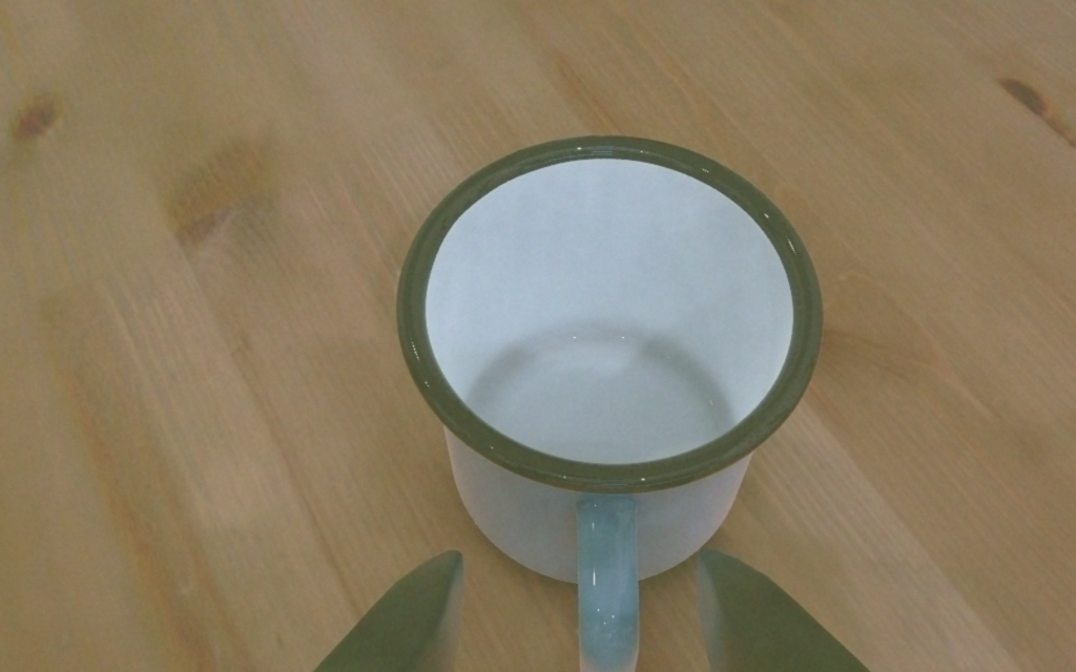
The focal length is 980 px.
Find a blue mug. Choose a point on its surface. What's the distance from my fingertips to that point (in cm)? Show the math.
Where the fingertips would meet: at (572, 594), depth ≈ 19.9 cm
Blue mug: at (597, 387), depth ≈ 28.6 cm
Forward = object depth - fingertip depth = 28.6 - 19.9 = 8.7 cm
Right of the fingertips ≈ 1.0 cm
Down from the fingertips ≈ -3.7 cm
Distance = √(forward² + right² + down²) = √(8.7² + 1.0² + (-3.7)²) = 9.5 cm
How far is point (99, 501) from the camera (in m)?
0.271
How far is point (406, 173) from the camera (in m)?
0.334
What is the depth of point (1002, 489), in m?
0.269
